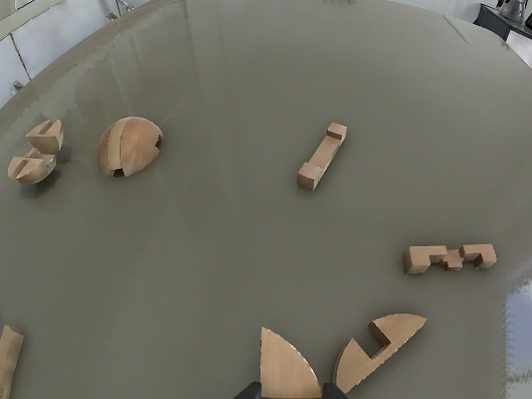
Q1. Tell me if the light wooden bar at (12,333) is further right than the fingers. Reply YES or NO.
A1. NO

Q2. Estimate depth: the light wooden bar at (12,333). Use m.
A2. 0.09 m

